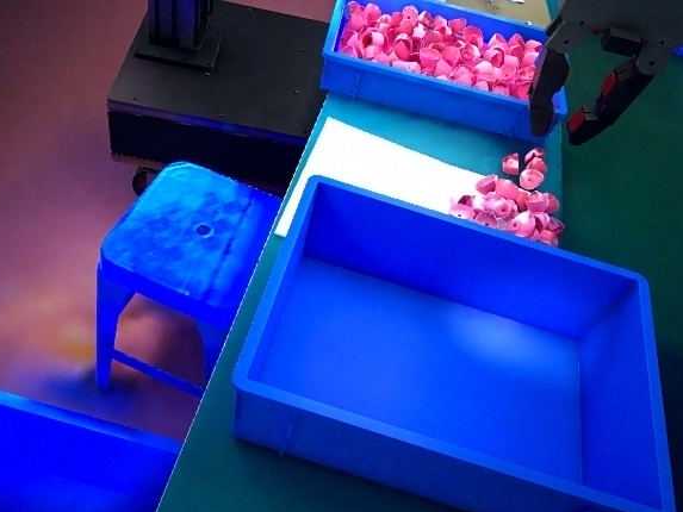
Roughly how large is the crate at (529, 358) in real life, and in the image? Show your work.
Actual size ≈ 40.9 cm
Opposite edges: (259, 303), (666, 430)
Apparent size = √((666 - 259)² + (430 - 303)²) = 426 px
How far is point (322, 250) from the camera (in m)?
0.82
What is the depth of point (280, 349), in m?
0.74
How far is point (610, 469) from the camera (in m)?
0.66
